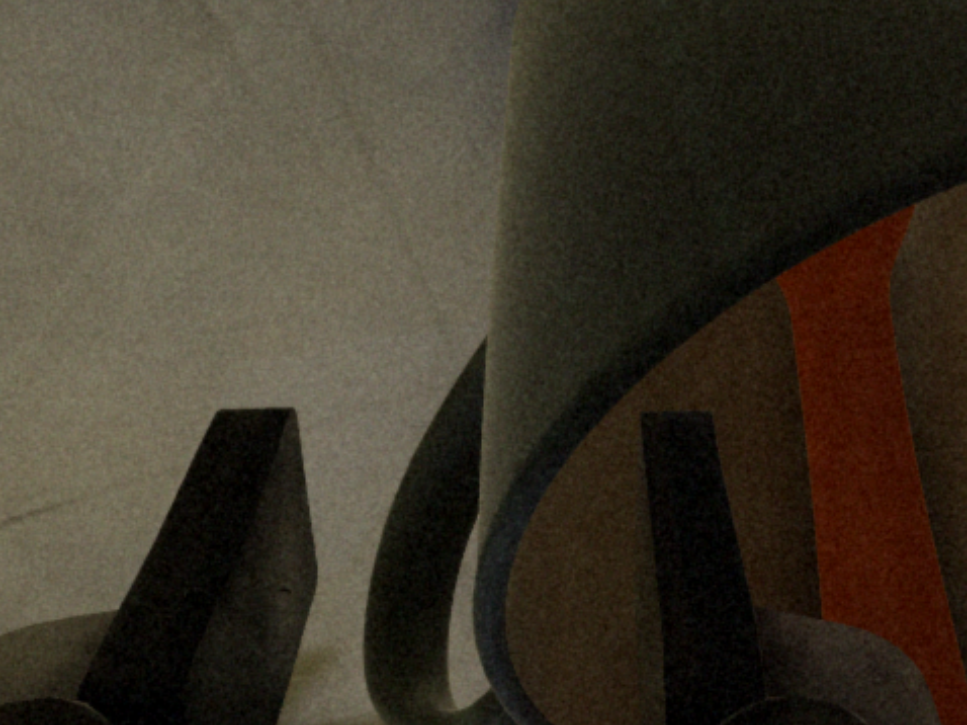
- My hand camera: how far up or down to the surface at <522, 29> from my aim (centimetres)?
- 2.9 cm up
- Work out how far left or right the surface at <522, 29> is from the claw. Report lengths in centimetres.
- 0.4 cm to the right
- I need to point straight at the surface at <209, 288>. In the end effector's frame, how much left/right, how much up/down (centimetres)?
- 5.0 cm to the left; 2.2 cm down
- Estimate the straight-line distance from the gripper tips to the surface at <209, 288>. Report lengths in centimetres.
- 10.4 cm
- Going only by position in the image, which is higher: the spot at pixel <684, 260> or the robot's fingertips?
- the spot at pixel <684, 260>
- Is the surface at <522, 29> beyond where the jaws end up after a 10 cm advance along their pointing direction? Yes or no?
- no
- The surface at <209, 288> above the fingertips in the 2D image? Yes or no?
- yes
